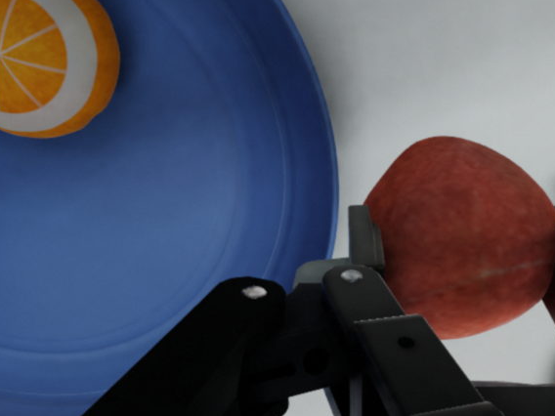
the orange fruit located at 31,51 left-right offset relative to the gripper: left by 128 millimeters
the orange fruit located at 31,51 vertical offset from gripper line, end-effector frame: up by 37 millimeters
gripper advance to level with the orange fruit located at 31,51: 57 millimeters
